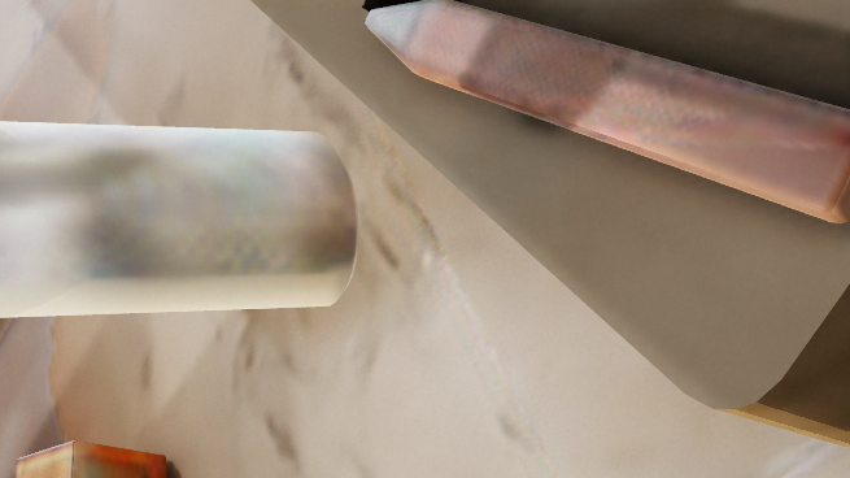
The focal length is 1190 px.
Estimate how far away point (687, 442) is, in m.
0.266
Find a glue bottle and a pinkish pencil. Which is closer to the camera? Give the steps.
Glue bottle: pixel (296, 244), depth ≈ 20.1 cm
Pinkish pencil: pixel (811, 173), depth ≈ 18.0 cm
Depths: 18.0 < 20.1
Closer to the camera: pinkish pencil
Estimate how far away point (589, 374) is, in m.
0.287
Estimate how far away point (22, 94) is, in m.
0.518
